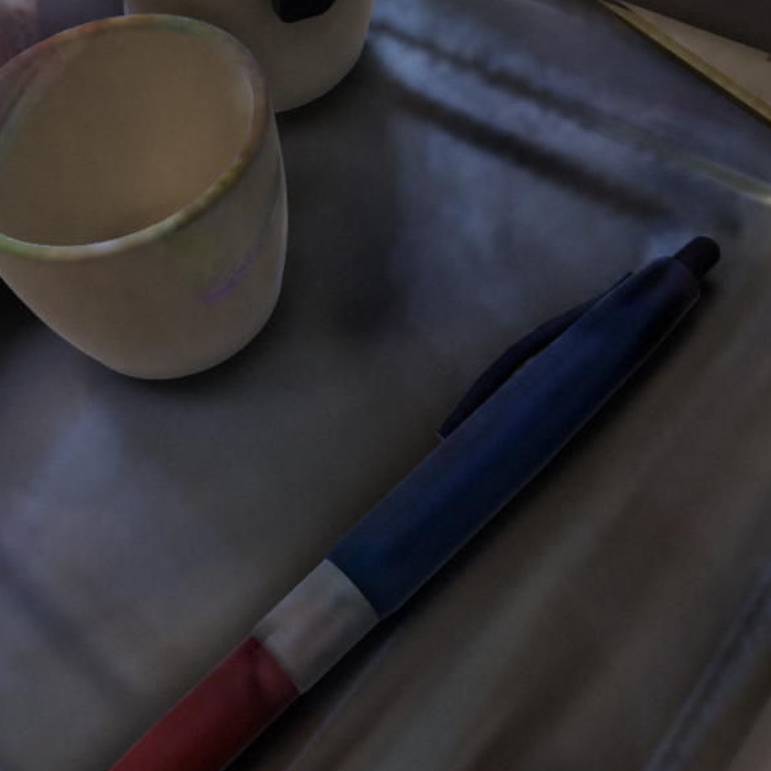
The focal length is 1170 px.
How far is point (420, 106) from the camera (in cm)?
26.1
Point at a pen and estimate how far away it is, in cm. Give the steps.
Location: (347, 580)
Edge pixels: (356, 523), (420, 586)
Span in the image = sqrt((420 - 356)^2 + (586 - 523)^2) = 90 px
Real span: about 1.4 cm
Distance = focal length * real span / span in the image = 1170 * 1.4 / 90 = 18.2 cm
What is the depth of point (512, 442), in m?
0.191
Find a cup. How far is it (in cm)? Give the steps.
Location: (120, 162)
Edge pixels: (33, 46), (257, 334)
Span in the image = sqrt((257 - 33)^2 + (334 - 46)^2) = 365 px
Real span: about 6.7 cm
Distance = focal length * real span / span in the image = 1170 * 6.7 / 365 = 21.5 cm
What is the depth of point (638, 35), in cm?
26.5
